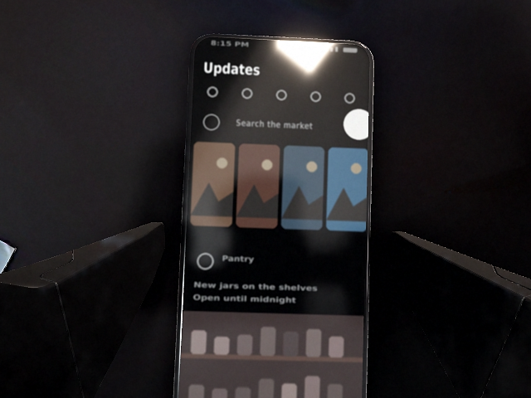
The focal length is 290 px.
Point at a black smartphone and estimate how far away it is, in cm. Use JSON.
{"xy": [311, 195], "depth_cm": 11.4}
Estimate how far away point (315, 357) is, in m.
0.112
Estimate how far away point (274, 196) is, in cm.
11.3
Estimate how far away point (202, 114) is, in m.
0.114
